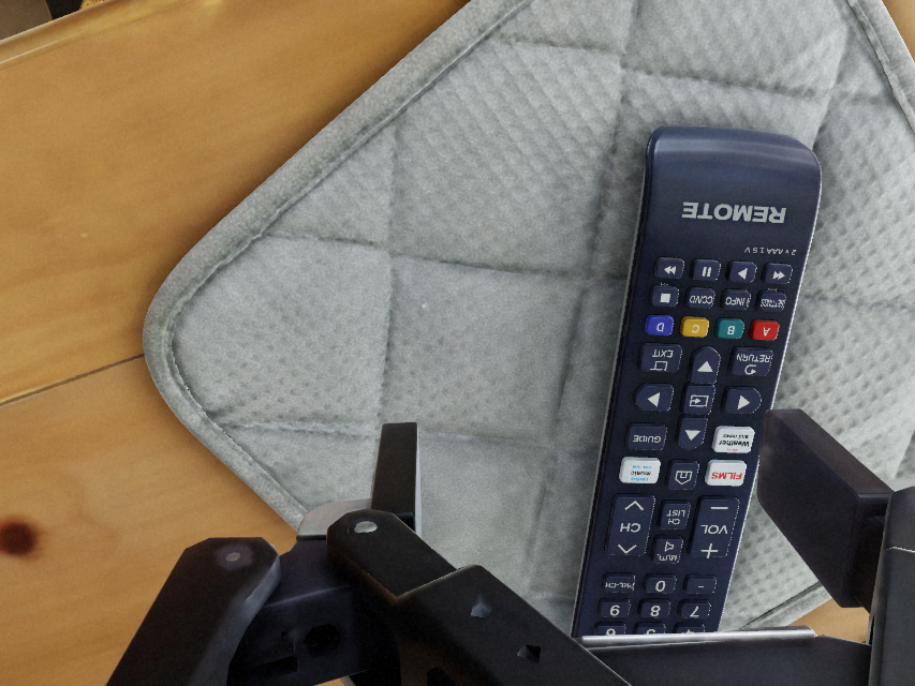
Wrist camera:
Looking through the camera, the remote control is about 20.1 cm away.
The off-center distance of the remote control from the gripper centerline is 3.0 cm to the right.
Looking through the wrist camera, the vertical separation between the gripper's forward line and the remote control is 0.8 cm up.
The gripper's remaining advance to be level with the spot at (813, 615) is 7.1 cm.
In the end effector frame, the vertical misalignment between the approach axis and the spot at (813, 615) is 9.9 cm down.
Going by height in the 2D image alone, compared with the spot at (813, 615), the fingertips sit higher.
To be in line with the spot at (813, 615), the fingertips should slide 9.7 cm to the right.
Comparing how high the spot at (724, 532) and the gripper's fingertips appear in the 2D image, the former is lower.
